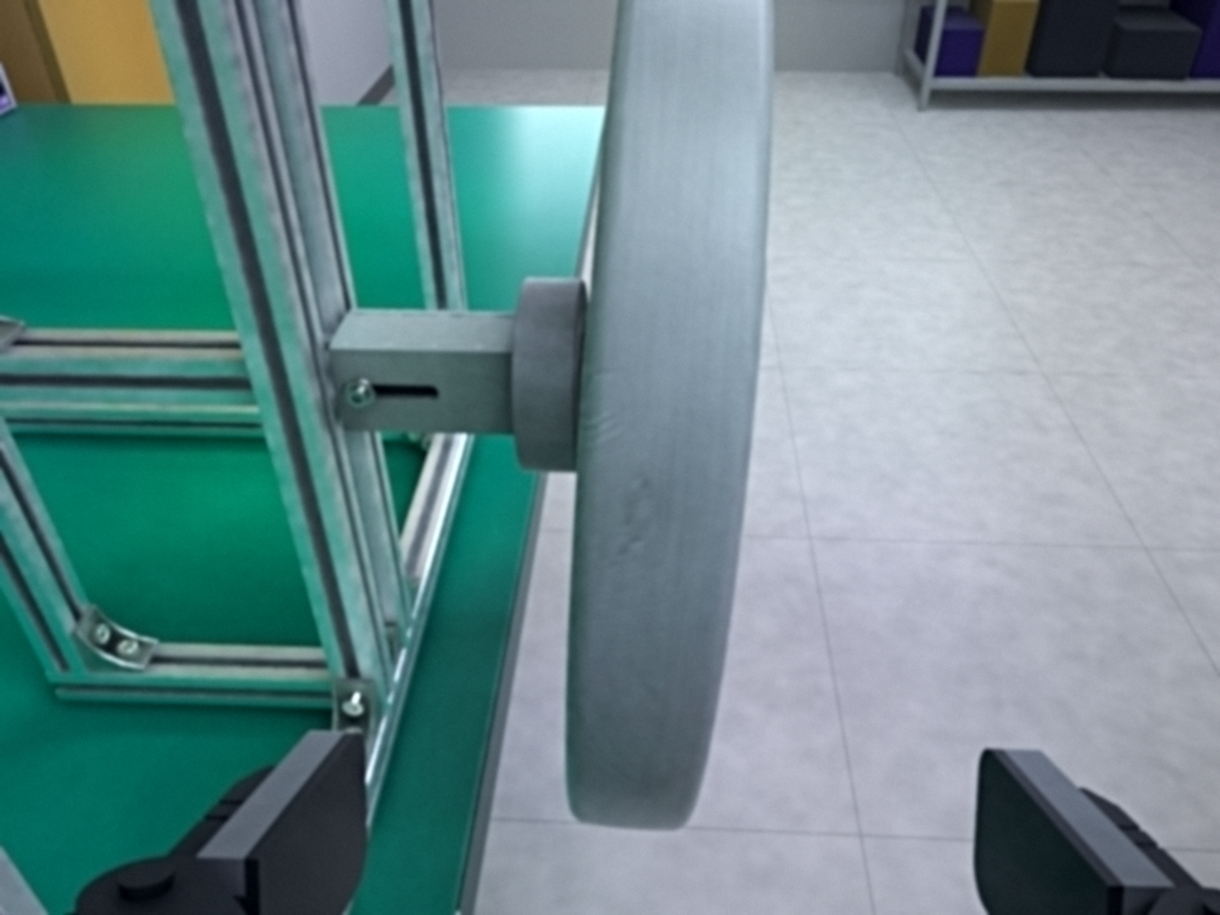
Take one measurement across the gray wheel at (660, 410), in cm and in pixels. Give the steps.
Actual size ≈ 3.6 cm
Edges: (580, 404), (754, 419)
Size in the image = sqrt((754 - 580)^2 + (419 - 404)^2) = 175 px
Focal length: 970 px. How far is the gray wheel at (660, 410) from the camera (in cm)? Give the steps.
Depth = focal length * actual size / size in the image = 970 * 3.6 / 175 = 20.0 cm
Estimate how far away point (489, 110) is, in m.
1.154
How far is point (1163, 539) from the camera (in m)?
1.762
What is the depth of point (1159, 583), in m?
1.671
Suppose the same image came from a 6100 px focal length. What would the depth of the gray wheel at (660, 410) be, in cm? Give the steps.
Depth = focal length * actual size / size in the image = 6100 * 3.6 / 175 = 125.5 cm
